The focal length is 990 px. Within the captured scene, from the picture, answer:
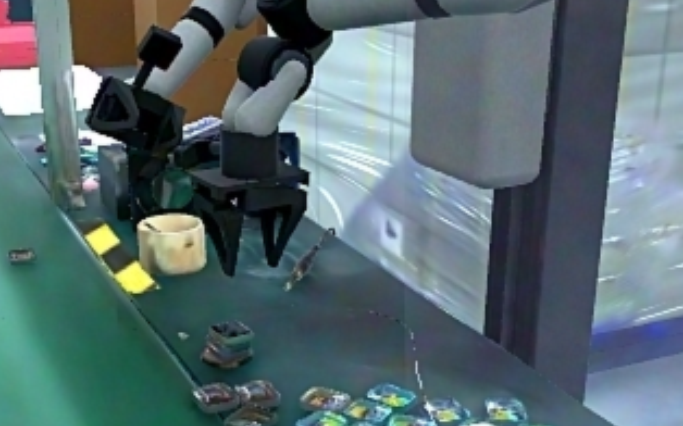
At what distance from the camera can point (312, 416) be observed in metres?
0.919

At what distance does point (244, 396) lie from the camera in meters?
0.960

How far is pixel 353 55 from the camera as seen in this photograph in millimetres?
2918

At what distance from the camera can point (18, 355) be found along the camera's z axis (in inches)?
41.50

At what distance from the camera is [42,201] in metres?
1.609

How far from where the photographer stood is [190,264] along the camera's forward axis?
1290mm

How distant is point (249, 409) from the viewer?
0.933m

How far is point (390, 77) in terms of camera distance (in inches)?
107.80

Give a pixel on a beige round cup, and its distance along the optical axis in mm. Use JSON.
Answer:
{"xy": [177, 235], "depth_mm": 1270}
